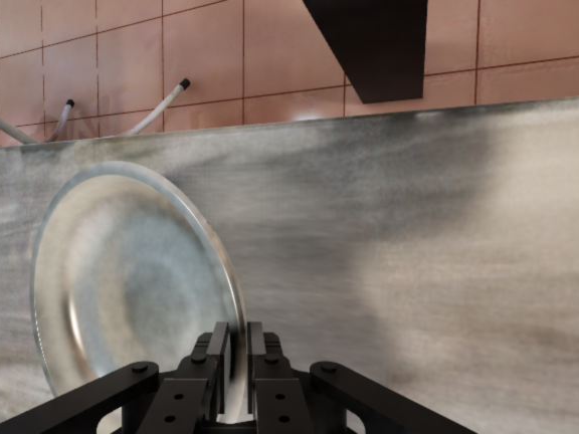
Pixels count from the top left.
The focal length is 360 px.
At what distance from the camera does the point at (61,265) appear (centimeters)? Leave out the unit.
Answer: 22.4
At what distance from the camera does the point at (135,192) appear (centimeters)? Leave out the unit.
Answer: 20.0
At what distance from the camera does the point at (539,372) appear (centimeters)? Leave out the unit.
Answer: 20.1
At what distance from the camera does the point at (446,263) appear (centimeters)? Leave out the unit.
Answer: 21.2
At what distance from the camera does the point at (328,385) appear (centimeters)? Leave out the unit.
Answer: 10.8
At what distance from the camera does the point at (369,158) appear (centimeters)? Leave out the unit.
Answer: 22.3
